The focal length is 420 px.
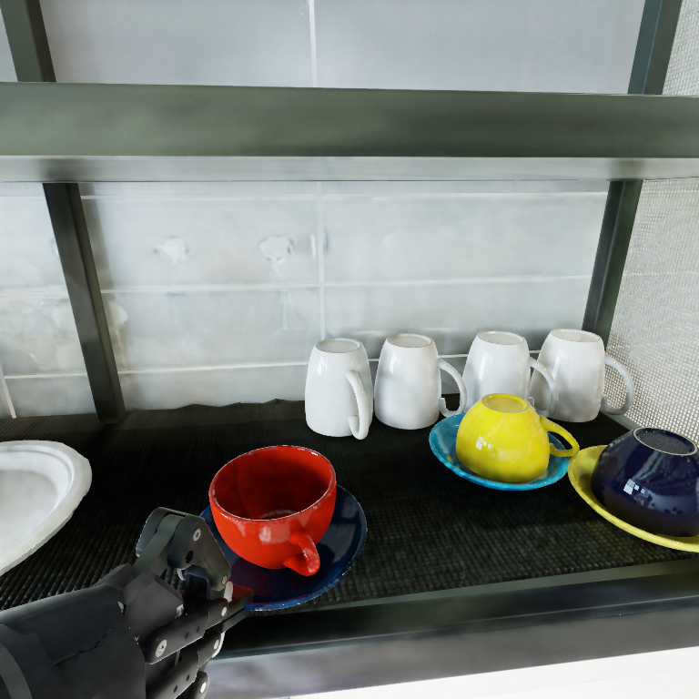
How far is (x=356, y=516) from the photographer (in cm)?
33.9

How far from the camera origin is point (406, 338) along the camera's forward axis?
0.52m

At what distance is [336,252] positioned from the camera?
515mm

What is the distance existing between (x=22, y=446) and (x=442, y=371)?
49.9cm

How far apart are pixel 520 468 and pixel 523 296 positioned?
0.855 feet

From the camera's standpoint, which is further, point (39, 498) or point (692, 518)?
point (39, 498)

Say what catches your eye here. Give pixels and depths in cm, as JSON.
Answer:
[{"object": "red cup", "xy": [268, 531], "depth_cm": 26.6}, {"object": "white cup", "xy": [415, 399], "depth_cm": 49.0}, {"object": "yellow cup", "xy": [517, 433], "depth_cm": 39.0}]

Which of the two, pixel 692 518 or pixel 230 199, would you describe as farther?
pixel 230 199

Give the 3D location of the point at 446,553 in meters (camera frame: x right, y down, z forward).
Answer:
(0.077, 0.163, 0.332)

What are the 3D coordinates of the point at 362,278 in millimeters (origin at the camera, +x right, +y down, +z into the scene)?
(17, -90, 529)

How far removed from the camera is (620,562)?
322 mm

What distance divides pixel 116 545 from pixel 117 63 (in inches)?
18.25

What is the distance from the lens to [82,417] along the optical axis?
21.22 inches

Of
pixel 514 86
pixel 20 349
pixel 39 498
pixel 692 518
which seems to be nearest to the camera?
pixel 692 518

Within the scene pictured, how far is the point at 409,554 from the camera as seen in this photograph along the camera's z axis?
33.2cm

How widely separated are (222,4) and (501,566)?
1.895 feet

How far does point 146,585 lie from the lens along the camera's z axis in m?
0.18

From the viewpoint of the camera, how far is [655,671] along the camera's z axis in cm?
84.5
